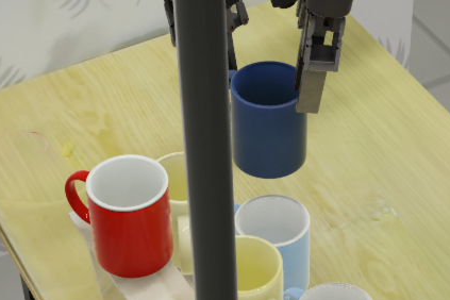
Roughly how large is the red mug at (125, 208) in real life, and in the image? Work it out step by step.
Real size ≈ 12.2 cm
Opposite edges: (106, 159), (151, 274)
Apparent size = √((151 - 106)² + (274 - 159)²) = 123 px
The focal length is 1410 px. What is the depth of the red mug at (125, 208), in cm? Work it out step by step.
Depth = focal length · real size / apparent size = 1410 · 12.2 / 123 = 139.9 cm
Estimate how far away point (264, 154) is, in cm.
145.3
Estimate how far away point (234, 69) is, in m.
1.50
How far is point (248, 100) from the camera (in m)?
1.49
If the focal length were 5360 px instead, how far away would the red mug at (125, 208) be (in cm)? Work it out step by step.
Depth = focal length · real size / apparent size = 5360 · 12.2 / 123 = 531.6 cm
